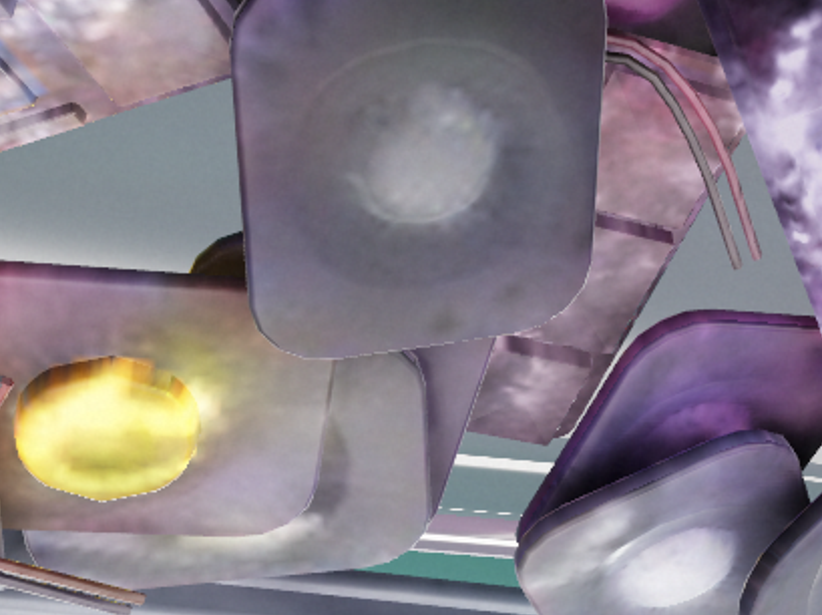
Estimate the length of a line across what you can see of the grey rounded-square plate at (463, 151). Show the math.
True span ≈ 3.8 cm
Edges: (237, 163), (600, 136)
Span in the image = √((600 - 237)² + (163 - 136)²) = 364 px
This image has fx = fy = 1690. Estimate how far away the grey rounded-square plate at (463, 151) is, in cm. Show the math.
Distance = focal length · true span / span in the image = 1690 · 3.8 / 364 = 17.6 cm
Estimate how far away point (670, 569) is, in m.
0.22
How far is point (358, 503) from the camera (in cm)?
20.7
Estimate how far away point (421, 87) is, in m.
0.17
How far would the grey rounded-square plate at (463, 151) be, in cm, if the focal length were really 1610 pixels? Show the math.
Distance = focal length · true span / span in the image = 1610 · 3.8 / 364 = 16.8 cm
